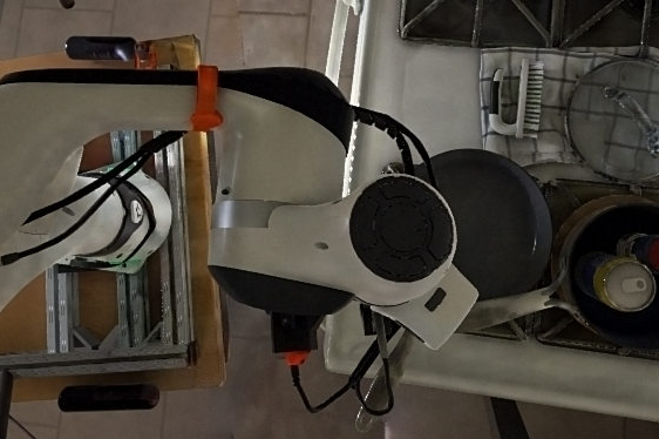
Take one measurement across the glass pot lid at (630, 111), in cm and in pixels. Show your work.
Physical size ~ 16.9 cm
Opposite edges: (630, 57), (630, 184)
Apparent size = 184 - 57 = 127 px
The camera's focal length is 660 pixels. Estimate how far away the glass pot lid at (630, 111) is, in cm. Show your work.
Depth = focal length * physical size / apparent size = 660 * 16.9 / 127 = 87.8 cm
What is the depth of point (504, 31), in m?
0.946
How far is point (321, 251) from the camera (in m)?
0.429
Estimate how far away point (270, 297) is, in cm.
44.8
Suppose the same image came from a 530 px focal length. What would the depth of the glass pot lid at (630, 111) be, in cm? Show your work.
Depth = focal length * physical size / apparent size = 530 * 16.9 / 127 = 70.5 cm
